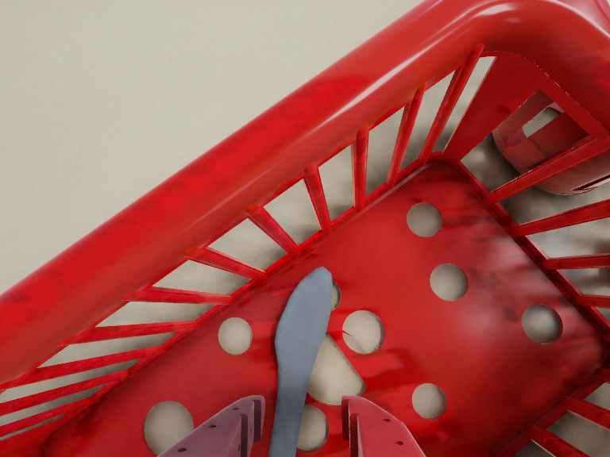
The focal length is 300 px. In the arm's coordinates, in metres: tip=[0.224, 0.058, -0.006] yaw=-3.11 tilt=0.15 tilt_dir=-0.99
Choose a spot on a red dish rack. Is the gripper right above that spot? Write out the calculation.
Red dish rack: at (376, 277)
Where the gripper would land: (310, 385)
Error right in the picture ≈ 0.026 m
Error up in the picture ≈ 0.041 m
Picture right, in the arm's axes = (cos(yaw), sin(yaw)) = (cos(-3.11), sin(-3.11)) = (-1.000, -0.032)
Picture up, in the arm's axes = (-sin(yaw), cos(yaw)) = (0.032, -1.000)
Move = error right × picture right + error up × picture up = 0.026 × (-1.000, -0.032) + 0.041 × (0.032, -1.000) = (-0.025, -0.042) m
Goal = tip + move = (0.224, 0.058) + (-0.025, -0.042) = (0.199, 0.016) m
Distance to move = √((-0.025)² + (-0.042)²) = 0.049 m
Lined up (within 0.02 m)? 0.049 ≥ 0.02, so no
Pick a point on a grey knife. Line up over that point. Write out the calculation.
Grey knife: at (299, 344)
Where the gripper would land: (310, 385)
Error right in the picture ≈ -0.003 m
Error up in the picture ≈ 0.016 m
Picture right, in the arm's axes = (cos(yaw), sin(yaw)) = (cos(-3.11), sin(-3.11)) = (-1.000, -0.032)
Picture up, in the arm's axes = (-sin(yaw), cos(yaw)) = (0.032, -1.000)
Move = error right × picture right + error up × picture up = -0.003 × (-1.000, -0.032) + 0.016 × (0.032, -1.000) = (0.004, -0.016) m
Goal = tip + move = (0.224, 0.058) + (0.004, -0.016) = (0.228, 0.042) m
Distance to move = √(0.004² + (-0.016)²) = 0.016 m
Lined up to begin with (within 0.02 m)? 0.016 < 0.02, so yes
